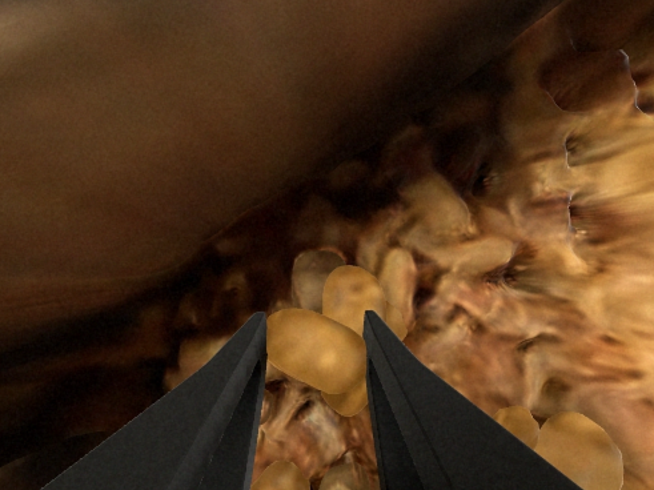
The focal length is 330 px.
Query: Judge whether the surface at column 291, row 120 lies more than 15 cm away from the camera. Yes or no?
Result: No
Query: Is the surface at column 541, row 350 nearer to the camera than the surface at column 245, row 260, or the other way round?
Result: The surface at column 541, row 350
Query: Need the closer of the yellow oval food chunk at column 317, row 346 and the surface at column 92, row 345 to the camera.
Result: The yellow oval food chunk at column 317, row 346
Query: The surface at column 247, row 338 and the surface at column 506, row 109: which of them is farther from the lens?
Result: The surface at column 506, row 109
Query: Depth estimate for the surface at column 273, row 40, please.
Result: 7.3 cm
